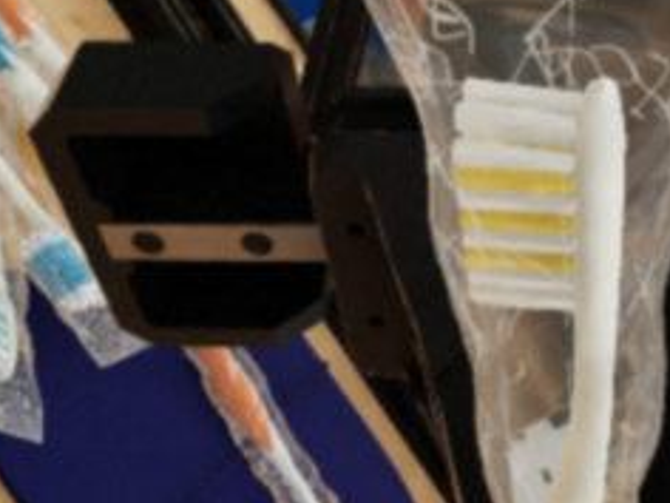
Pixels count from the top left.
depth to the point at column 231, row 268: 26.0 centimeters
the point at column 129, row 254 vs the point at column 38, row 470 closest: the point at column 129, row 254
camera proximity the point at column 24, row 467 vs the point at column 222, row 32: the point at column 24, row 467
the point at column 126, row 393 range from camera: 41.3 centimeters
depth of the point at column 234, row 174: 23.4 centimeters
